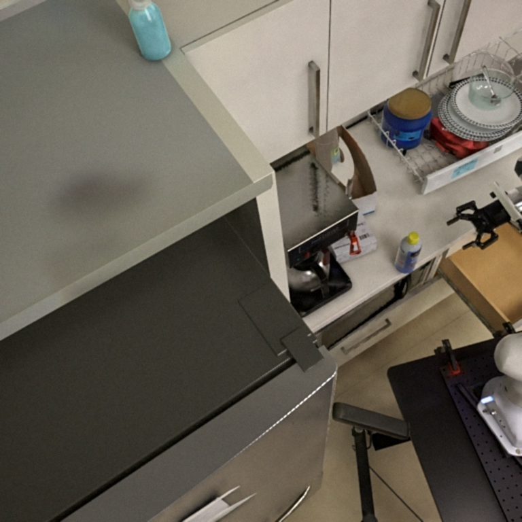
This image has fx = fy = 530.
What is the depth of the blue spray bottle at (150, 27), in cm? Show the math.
True size: about 5.6 cm
Edge pixels: (134, 32), (164, 23)
Size in pixels = sqrt((164 - 134)^2 + (32 - 23)^2) = 31 px
Distance = focal length * true size / size in pixels = 530 * 5.6 / 31 = 95.7 cm
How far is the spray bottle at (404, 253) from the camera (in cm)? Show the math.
True size: about 6.6 cm
Edge pixels: (397, 251), (417, 258)
Size in pixels = sqrt((417 - 397)^2 + (258 - 251)^2) = 21 px
Distance = focal length * true size / size in pixels = 530 * 6.6 / 21 = 166.6 cm
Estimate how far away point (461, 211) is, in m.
1.671
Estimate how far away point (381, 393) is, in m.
2.447
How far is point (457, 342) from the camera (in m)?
2.519
